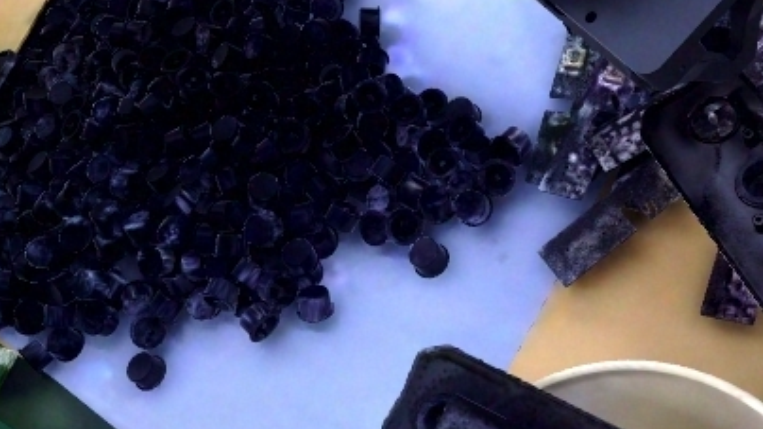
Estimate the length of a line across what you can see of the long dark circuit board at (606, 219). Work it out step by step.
Physical span ≈ 2.5 cm
Opposite edges: (594, 204), (624, 241)
Span in pixels = √((624 − 594)² + (241 − 204)²) = 48 px
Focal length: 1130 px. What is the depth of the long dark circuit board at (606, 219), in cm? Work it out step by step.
Distance from the camera = focal length × physical span / span in pixels = 1130 × 2.5 / 48 = 58.9 cm
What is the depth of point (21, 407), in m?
0.67
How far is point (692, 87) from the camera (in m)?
0.47
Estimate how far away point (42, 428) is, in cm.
65.6
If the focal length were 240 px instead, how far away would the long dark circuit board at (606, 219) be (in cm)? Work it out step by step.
Distance from the camera = focal length × physical span / span in pixels = 240 × 2.5 / 48 = 12.5 cm
